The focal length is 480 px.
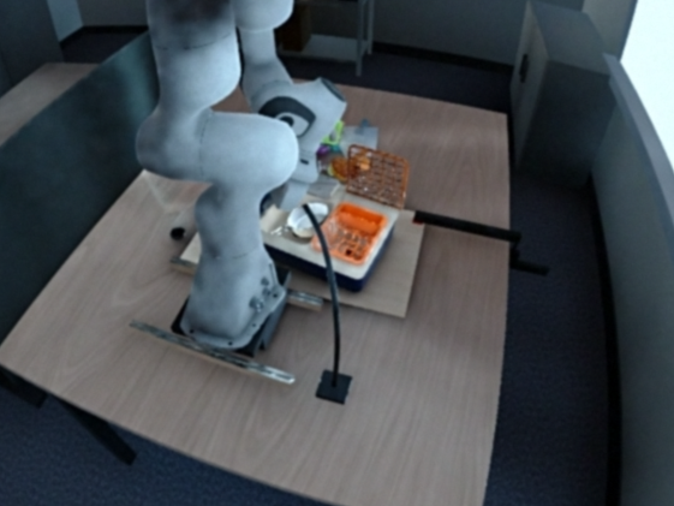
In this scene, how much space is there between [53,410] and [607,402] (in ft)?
7.063

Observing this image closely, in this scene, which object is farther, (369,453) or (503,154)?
(503,154)

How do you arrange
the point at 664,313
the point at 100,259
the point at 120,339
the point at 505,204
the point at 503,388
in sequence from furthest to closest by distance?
the point at 503,388 → the point at 664,313 → the point at 505,204 → the point at 100,259 → the point at 120,339

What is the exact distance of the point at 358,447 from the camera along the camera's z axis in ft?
2.767

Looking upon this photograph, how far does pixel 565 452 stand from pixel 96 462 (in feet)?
5.491

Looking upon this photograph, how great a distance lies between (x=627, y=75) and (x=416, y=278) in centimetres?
174.9

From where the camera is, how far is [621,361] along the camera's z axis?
1659 mm

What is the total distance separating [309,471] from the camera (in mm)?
809

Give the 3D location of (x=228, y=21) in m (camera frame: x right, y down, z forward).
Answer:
(-0.128, -0.283, 0.528)

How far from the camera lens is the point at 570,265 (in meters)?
2.127

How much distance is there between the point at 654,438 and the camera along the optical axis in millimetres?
1249

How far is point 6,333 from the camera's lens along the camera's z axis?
0.942 m

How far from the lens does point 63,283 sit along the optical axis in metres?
1.063

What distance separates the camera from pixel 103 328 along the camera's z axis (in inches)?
38.80

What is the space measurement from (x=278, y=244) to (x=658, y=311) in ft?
4.474

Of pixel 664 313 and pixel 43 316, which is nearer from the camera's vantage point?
pixel 43 316

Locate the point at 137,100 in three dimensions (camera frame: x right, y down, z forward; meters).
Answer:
(-0.563, -0.434, 1.237)
